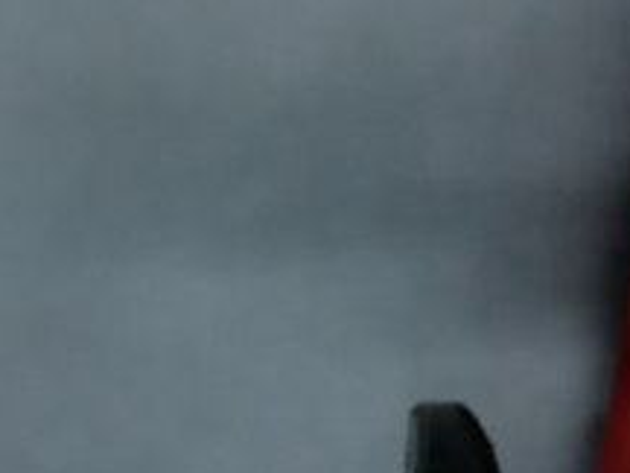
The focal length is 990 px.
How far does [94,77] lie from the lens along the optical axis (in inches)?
4.91

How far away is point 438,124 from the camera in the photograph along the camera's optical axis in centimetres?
13.9

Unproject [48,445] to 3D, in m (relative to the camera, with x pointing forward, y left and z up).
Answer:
(0.145, 0.039, -0.031)

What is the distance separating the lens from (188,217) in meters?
0.14

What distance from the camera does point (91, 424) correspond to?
0.475 ft

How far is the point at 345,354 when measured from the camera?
15.0cm

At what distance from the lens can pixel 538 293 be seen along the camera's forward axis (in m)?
0.15

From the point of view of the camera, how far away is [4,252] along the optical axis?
0.430ft

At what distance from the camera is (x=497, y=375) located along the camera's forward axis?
0.521ft

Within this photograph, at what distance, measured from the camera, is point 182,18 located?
0.12 metres

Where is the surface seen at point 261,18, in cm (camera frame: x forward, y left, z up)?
(12.7, 0.7, 2.8)
